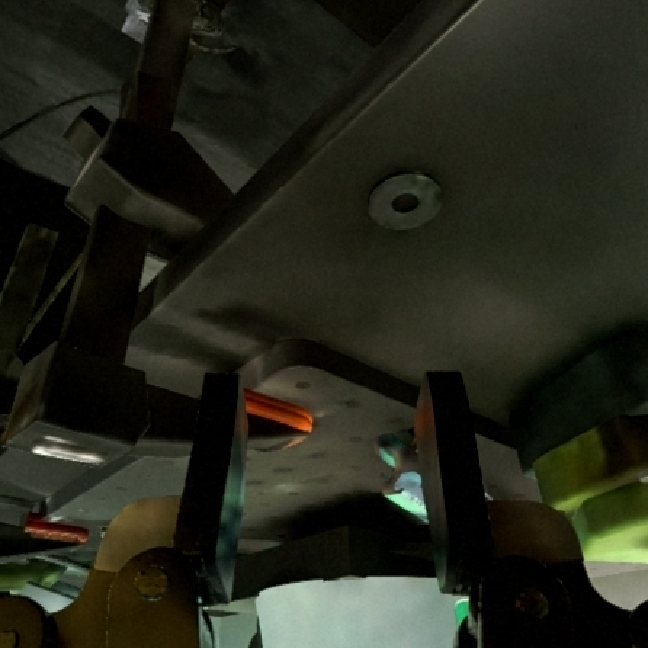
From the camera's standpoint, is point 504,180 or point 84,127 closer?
point 504,180

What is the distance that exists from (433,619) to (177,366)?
0.573 feet

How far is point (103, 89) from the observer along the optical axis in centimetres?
104.5

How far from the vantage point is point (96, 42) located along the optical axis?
0.97 meters

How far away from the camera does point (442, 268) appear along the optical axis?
17.4 cm

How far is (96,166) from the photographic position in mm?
205

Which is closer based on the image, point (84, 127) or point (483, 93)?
point (483, 93)

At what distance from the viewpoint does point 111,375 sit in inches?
6.96

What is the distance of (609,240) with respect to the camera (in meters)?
0.17

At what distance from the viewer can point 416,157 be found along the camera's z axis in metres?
0.14

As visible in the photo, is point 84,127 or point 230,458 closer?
point 230,458

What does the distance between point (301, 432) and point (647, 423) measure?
0.12m

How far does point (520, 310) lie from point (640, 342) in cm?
4.5

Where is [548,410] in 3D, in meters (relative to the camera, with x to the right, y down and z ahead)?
(0.091, 0.035, 0.234)

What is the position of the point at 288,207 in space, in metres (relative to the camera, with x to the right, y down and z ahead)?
(-0.010, -0.032, 0.151)

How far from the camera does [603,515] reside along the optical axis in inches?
7.97

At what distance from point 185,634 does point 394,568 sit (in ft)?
0.81
